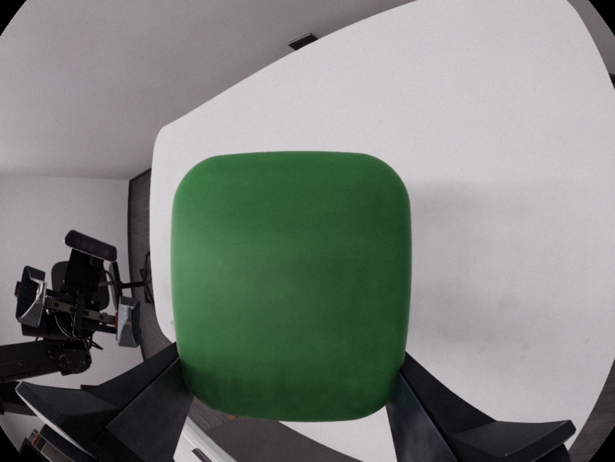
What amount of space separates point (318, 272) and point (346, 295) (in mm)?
10

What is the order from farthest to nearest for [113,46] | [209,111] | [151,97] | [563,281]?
[151,97] > [113,46] > [209,111] > [563,281]

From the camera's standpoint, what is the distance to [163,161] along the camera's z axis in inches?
17.28

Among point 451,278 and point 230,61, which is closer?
point 451,278

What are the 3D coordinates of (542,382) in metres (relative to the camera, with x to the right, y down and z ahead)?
(0.166, 0.107, 0.097)

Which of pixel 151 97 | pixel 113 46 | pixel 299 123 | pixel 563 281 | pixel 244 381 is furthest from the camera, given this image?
pixel 151 97

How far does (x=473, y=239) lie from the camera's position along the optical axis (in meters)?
0.138

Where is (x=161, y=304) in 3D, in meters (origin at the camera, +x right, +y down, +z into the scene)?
(-0.317, 0.159, 0.464)

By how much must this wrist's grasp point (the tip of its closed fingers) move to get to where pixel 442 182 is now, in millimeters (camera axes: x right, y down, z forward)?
(97, -82, 49)

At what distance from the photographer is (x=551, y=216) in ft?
0.342

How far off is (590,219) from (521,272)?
0.063 meters

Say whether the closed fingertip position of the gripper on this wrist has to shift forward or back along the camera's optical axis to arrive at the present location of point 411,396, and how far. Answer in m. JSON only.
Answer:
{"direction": "back", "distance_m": 0.040}

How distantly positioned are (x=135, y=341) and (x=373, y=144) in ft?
1.078

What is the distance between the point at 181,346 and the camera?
74 millimetres

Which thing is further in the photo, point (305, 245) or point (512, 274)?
point (512, 274)

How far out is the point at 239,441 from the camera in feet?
1.251

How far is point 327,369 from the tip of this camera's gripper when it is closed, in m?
0.037

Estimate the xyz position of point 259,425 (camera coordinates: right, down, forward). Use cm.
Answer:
(-11.0, 43.9, 44.3)

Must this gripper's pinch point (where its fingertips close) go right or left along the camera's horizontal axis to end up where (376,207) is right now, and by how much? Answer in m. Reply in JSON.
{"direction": "right", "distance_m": 0.027}

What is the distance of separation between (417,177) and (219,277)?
14.6cm

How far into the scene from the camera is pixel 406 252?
0.245 feet

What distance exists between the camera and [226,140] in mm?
295

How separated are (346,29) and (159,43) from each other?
26.67 inches

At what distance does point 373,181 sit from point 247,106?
256 mm

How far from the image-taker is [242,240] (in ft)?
0.229

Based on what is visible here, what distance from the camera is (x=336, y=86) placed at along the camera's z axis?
19.7 cm
